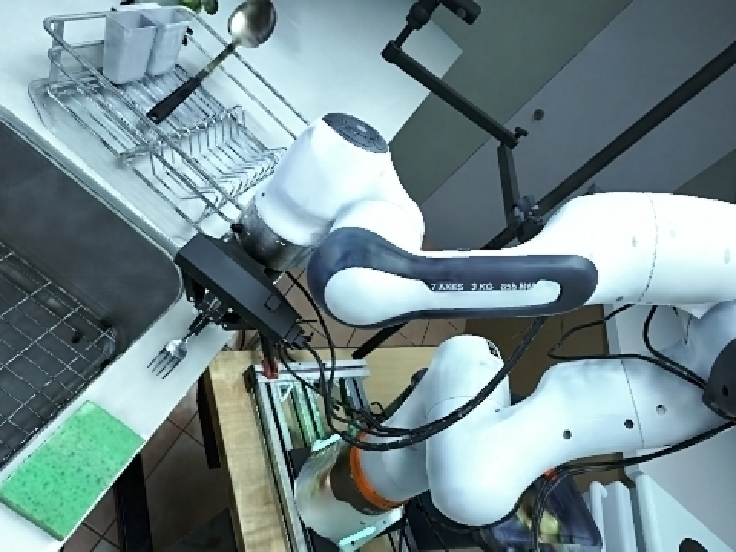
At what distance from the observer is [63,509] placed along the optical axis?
0.482m

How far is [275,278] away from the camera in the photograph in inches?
23.34

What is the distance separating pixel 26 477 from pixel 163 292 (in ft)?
1.157

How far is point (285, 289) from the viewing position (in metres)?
2.158

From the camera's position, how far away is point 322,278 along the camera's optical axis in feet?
1.480

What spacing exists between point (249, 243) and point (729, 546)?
4.836 ft

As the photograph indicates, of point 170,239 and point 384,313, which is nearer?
point 384,313

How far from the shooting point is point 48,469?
1.616ft

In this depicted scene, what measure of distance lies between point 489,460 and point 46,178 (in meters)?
0.731

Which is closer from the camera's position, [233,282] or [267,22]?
[233,282]

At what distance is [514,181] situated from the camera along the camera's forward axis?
3.334 feet

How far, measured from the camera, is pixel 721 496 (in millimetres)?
1444

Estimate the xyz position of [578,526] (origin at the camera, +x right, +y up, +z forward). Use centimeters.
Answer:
(40.2, -47.9, 97.8)

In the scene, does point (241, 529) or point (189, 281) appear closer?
point (189, 281)

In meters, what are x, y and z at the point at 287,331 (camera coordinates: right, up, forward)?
(-0.083, -0.058, 0.526)

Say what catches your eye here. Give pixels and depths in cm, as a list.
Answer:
- utensil holder (152,45): 85.1 cm
- green sponge (92,462): 51.9 cm
- black handled serving spoon (253,20): 94.8 cm
- metal dish rack (59,40): 67.3 cm
- metal utensil (175,348): 64.6 cm

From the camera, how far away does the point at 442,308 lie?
460 mm

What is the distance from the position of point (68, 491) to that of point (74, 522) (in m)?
0.029
